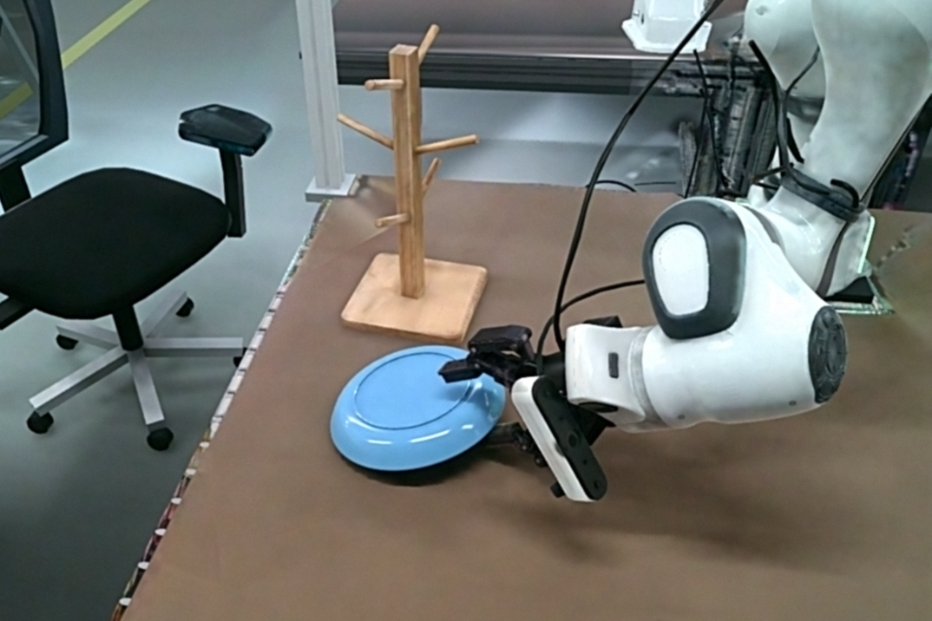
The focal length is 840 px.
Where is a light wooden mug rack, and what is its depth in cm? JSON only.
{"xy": [417, 284], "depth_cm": 108.9}
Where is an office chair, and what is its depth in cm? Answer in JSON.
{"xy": [117, 238], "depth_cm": 181.8}
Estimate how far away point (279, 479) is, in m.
0.887
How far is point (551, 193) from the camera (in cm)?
132.5
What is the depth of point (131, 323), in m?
2.049
